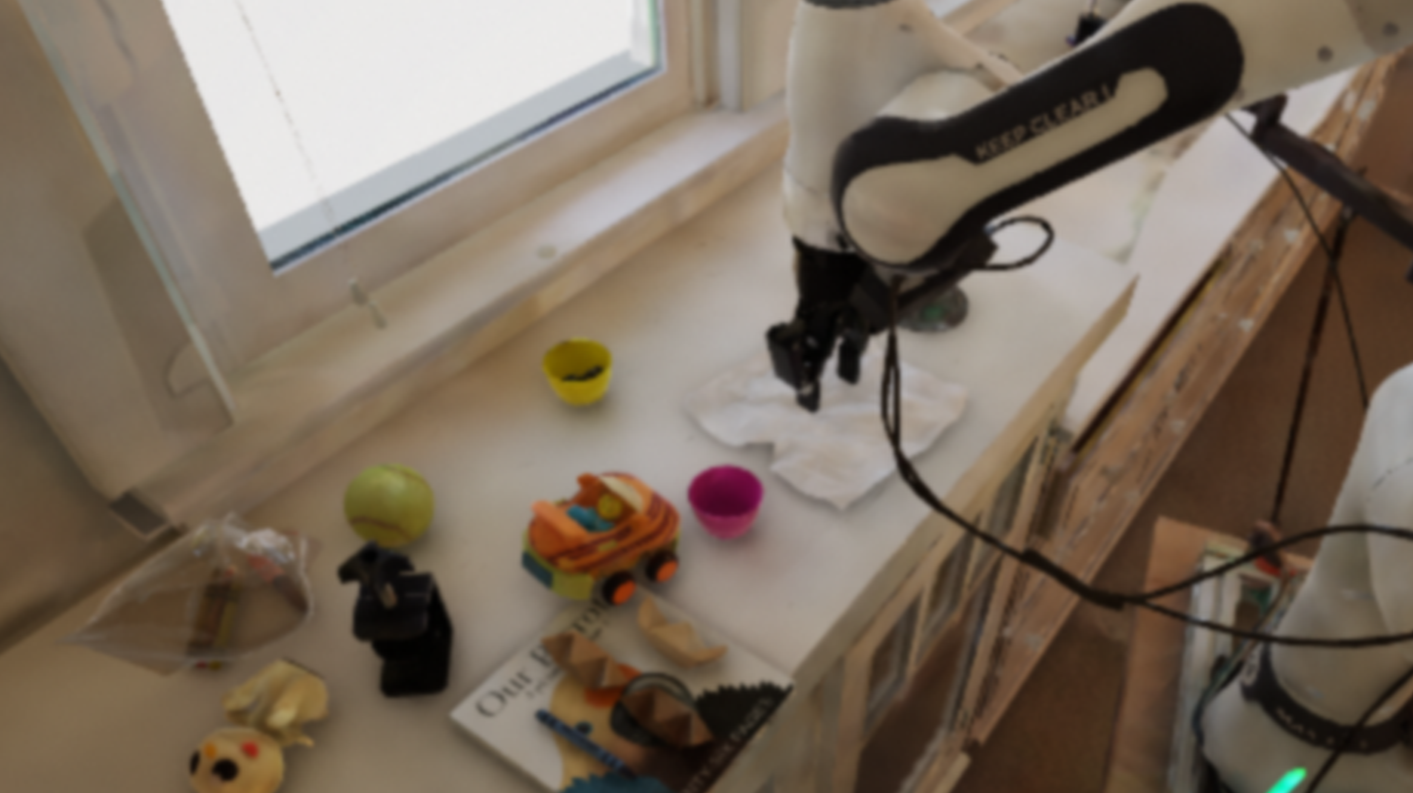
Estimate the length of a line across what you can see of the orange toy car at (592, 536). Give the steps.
Physical size ≈ 11.7 cm
Edge pixels: (525, 530), (678, 544)
Size in the image = sqrt((678 - 525)^2 + (544 - 530)^2) = 154 px
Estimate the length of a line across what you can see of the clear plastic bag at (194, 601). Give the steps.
Physical size ≈ 8.6 cm
Edge pixels: (159, 553), (236, 657)
Size in the image = sqrt((236 - 159)^2 + (657 - 553)^2) = 129 px
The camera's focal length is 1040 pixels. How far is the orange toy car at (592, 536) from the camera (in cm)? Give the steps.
Depth = focal length * physical size / size in the image = 1040 * 11.7 / 154 = 79.0 cm
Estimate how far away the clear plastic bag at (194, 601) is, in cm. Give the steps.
Depth = focal length * physical size / size in the image = 1040 * 8.6 / 129 = 69.3 cm
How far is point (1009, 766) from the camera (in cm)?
193.8
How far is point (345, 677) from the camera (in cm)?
74.4
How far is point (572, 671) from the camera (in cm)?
73.6
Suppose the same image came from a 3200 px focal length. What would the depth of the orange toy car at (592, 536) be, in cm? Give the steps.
Depth = focal length * physical size / size in the image = 3200 * 11.7 / 154 = 243.1 cm
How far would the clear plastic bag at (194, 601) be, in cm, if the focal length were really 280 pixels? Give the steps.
Depth = focal length * physical size / size in the image = 280 * 8.6 / 129 = 18.7 cm
